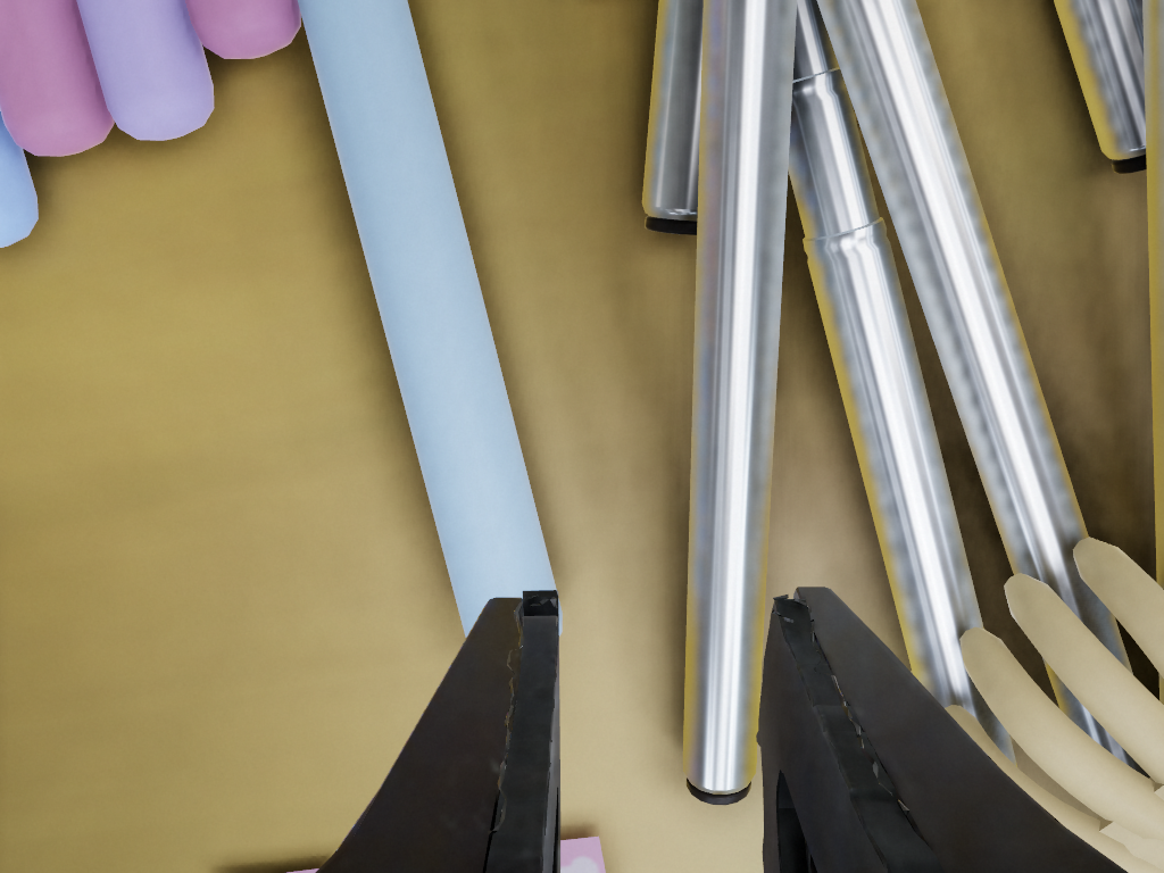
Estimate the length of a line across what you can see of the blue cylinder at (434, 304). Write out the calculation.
Actual size ~ 1.3 cm
Opposite edges: (380, 318), (481, 292)
Size in the image = sqrt((481 - 380)**2 + (318 - 292)**2) = 104 px
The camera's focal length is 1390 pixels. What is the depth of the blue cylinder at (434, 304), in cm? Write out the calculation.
Depth = focal length * actual size / size in the image = 1390 * 1.3 / 104 = 17.4 cm
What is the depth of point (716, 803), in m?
0.179
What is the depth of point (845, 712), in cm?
8.2
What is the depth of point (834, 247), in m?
0.156
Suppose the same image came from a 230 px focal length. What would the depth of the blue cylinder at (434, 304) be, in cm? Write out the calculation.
Depth = focal length * actual size / size in the image = 230 * 1.3 / 104 = 2.9 cm
